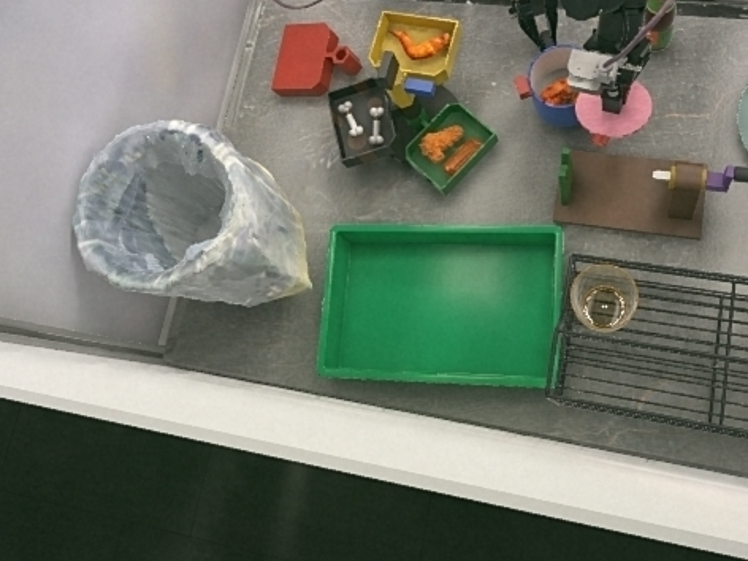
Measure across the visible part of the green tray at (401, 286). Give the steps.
True span: about 23.9 cm
Edge pixels: (436, 381), (444, 225)
Span in pixels = sqrt((444 - 436)^2 + (381 - 225)^2) = 156 px
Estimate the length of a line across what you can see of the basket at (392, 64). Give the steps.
True span: about 15.3 cm
Edge pixels: (398, 106), (423, 15)
Span in pixels = sqrt((423 - 398)^2 + (106 - 15)^2) = 94 px
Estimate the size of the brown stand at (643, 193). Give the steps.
True span: about 23.3 cm
Edge pixels: (557, 184), (705, 201)
Span in pixels = sqrt((705 - 557)^2 + (201 - 184)^2) = 149 px
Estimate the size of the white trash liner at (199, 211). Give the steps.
True span: about 32.6 cm
Edge pixels: (77, 196), (302, 224)
Span in pixels = sqrt((302 - 77)^2 + (224 - 196)^2) = 227 px
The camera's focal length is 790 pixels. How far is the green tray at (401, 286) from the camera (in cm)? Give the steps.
Distance from the camera = focal length * true span / span in pixels = 790 * 23.9 / 156 = 121.0 cm
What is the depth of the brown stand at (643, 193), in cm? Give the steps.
Distance from the camera = focal length * true span / span in pixels = 790 * 23.3 / 149 = 123.5 cm
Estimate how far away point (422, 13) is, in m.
1.415
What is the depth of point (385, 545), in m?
1.900
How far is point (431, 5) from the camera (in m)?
1.416
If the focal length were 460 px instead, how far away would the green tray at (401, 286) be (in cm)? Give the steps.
Distance from the camera = focal length * true span / span in pixels = 460 * 23.9 / 156 = 70.5 cm
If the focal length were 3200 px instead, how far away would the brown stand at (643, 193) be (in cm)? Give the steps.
Distance from the camera = focal length * true span / span in pixels = 3200 * 23.3 / 149 = 500.4 cm
